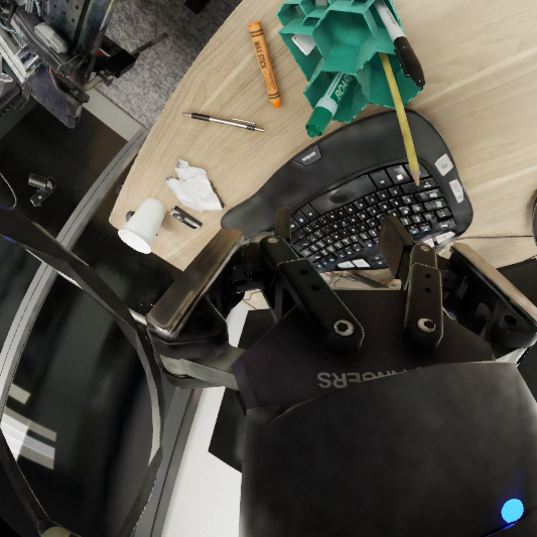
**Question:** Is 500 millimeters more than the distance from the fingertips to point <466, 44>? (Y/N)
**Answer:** Y.

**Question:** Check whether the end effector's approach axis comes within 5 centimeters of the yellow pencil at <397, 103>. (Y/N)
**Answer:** N.

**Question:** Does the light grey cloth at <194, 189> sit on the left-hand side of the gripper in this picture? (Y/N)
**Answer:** Y.

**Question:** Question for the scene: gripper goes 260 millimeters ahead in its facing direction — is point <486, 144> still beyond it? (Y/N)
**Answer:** N.

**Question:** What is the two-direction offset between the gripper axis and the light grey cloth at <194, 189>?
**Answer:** Left by 21.9 centimeters, down by 10.0 centimeters.

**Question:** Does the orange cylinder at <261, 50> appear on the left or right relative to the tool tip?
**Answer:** Left.

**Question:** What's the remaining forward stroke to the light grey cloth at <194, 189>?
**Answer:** 34.9 centimeters.

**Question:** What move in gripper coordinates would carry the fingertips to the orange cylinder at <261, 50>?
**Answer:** Left by 6.3 centimeters, up by 12.5 centimeters, forward by 18.8 centimeters.

